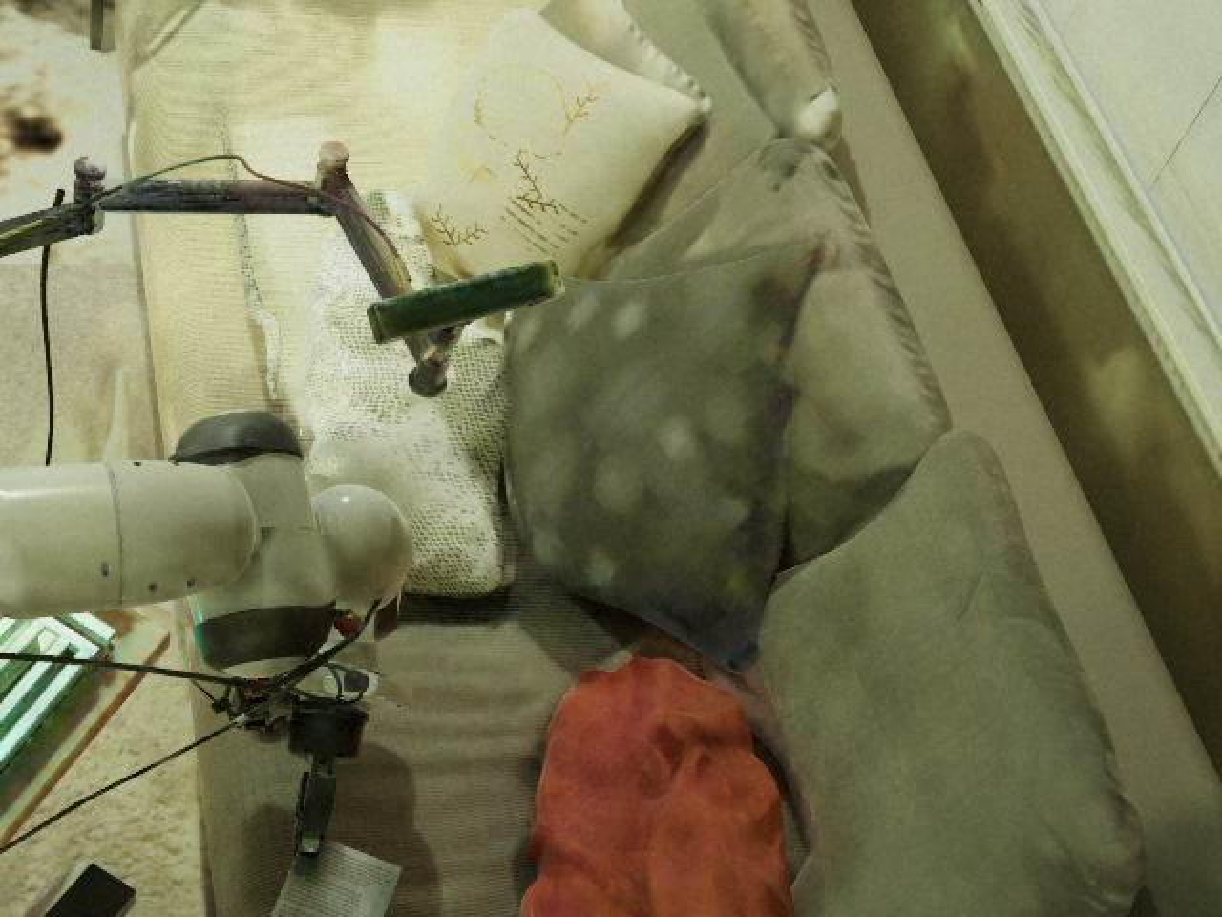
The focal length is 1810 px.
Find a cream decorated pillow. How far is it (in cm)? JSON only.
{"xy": [503, 144], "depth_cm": 243.8}
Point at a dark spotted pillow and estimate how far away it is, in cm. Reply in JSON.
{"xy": [684, 449], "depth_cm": 215.9}
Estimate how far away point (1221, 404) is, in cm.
209.6
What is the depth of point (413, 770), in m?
2.063
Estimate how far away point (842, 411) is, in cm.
207.7
